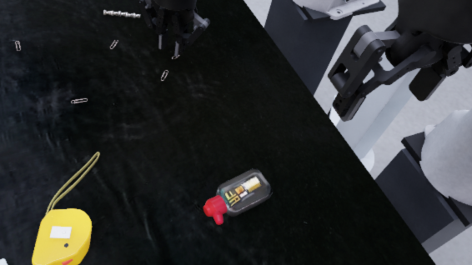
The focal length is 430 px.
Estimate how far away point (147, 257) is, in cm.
59.9
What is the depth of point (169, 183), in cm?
67.5
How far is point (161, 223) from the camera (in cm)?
63.2
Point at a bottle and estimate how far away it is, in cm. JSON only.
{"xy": [248, 192], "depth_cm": 64.4}
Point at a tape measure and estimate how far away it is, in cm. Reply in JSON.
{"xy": [58, 236], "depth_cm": 57.0}
